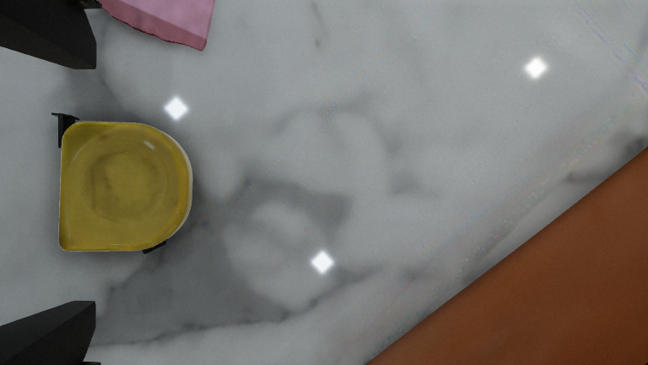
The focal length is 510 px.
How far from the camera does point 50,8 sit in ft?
0.453

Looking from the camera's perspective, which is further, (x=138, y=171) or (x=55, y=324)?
(x=138, y=171)

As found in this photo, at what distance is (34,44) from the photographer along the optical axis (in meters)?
0.141

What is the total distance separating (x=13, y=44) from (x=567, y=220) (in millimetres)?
225

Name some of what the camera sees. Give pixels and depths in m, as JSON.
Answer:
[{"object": "yellow tape measure", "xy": [117, 173], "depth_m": 0.201}]

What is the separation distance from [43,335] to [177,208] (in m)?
0.076

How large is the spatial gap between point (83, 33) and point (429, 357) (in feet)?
0.551

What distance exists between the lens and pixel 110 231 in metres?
0.201

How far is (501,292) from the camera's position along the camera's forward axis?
21.4 cm

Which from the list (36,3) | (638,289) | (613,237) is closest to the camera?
(36,3)

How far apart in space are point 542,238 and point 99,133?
0.642 feet

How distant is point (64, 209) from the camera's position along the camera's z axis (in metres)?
0.199

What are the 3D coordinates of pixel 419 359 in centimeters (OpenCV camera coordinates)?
(3.8, 7.0, 20.3)

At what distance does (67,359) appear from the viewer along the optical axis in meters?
0.150

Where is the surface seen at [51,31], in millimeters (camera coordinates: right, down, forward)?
(-74, -41, 139)

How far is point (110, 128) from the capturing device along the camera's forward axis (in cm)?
20.1

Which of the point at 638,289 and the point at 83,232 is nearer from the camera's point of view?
the point at 638,289

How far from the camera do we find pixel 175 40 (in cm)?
22.0
